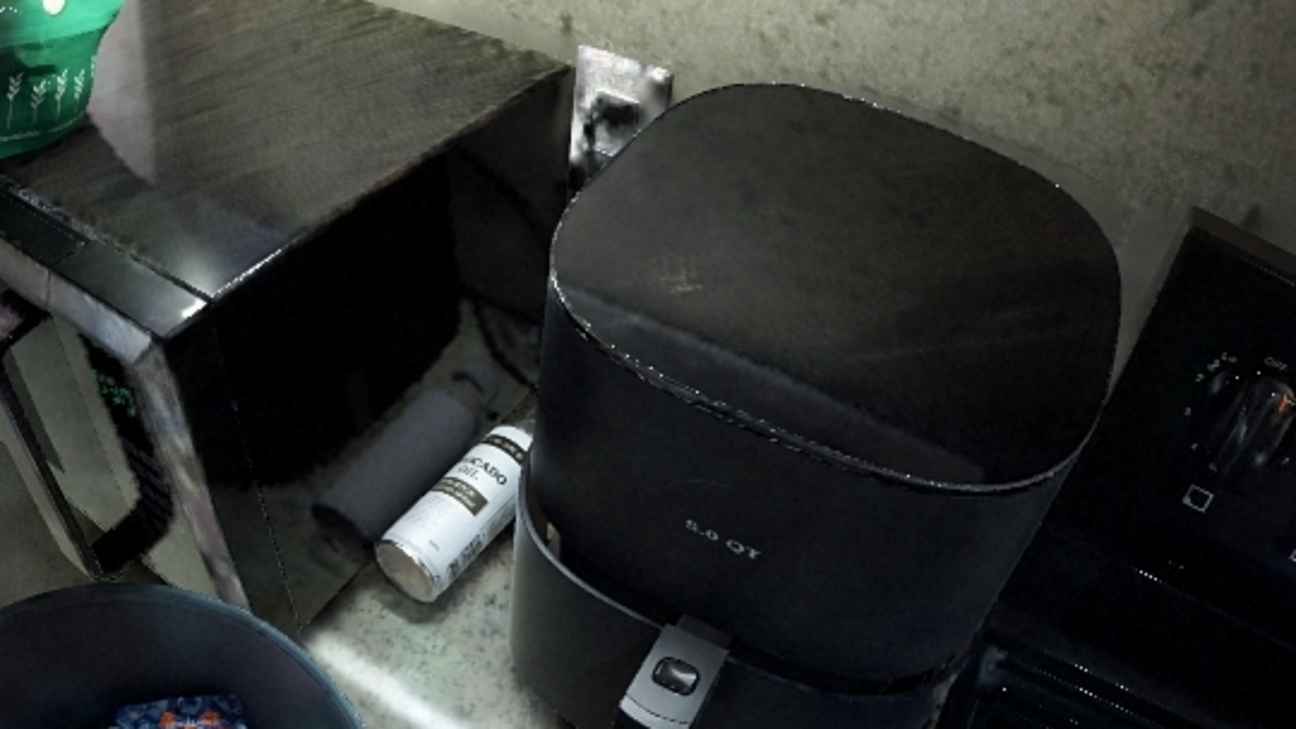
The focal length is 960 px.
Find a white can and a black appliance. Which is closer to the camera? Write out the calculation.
White can: at (440, 547), depth: about 58.4 cm
Black appliance: at (855, 286), depth: about 40.2 cm
Compare the depths: 40.2 < 58.4
Closer to the camera: black appliance
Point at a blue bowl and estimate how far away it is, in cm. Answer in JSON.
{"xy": [42, 694], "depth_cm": 45.2}
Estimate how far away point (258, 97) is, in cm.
50.7
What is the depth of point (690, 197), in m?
0.437
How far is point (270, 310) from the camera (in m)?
0.415
